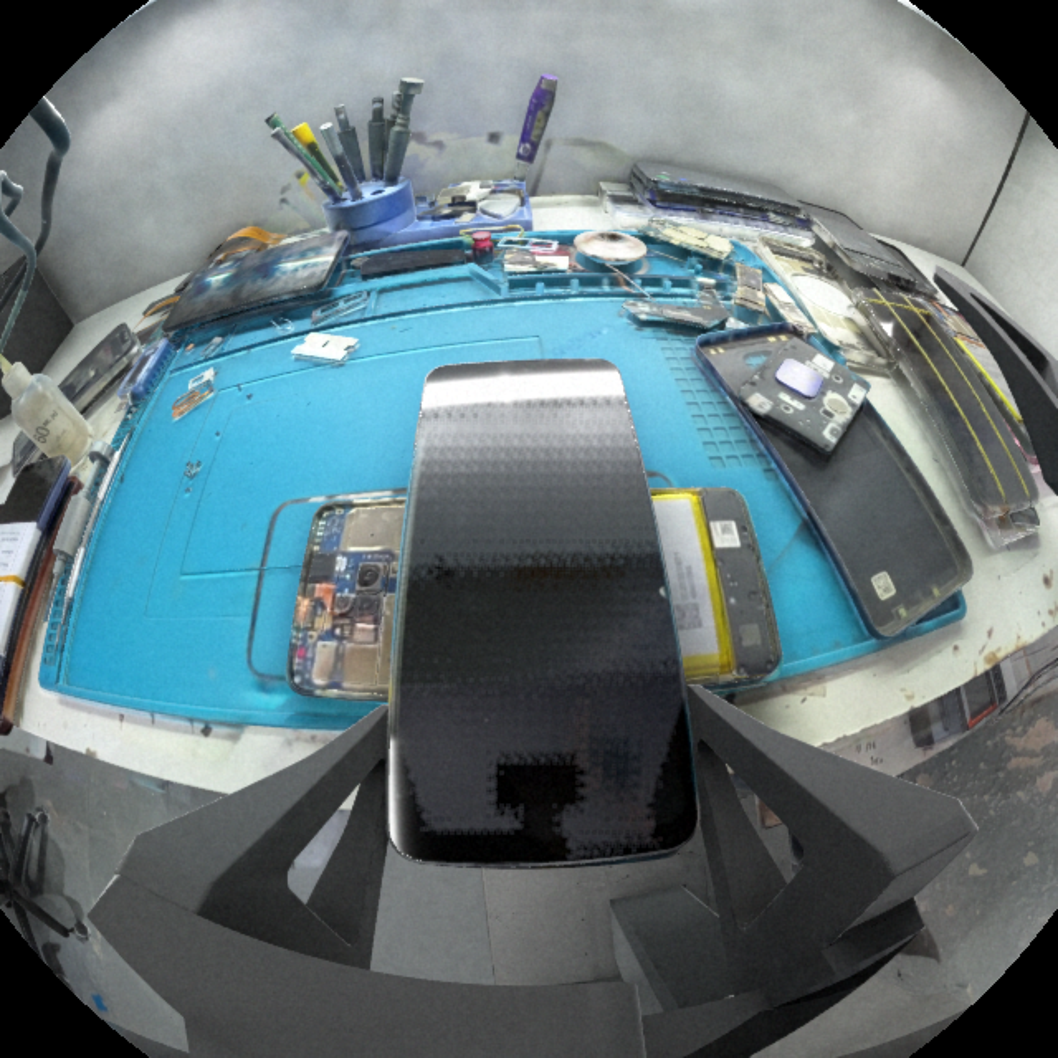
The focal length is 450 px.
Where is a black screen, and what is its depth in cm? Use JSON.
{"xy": [551, 724], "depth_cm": 10.1}
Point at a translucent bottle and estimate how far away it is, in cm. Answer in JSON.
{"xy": [57, 433], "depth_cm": 17.3}
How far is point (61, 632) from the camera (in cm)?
14.0
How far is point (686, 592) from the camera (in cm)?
13.9
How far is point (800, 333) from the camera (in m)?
0.21
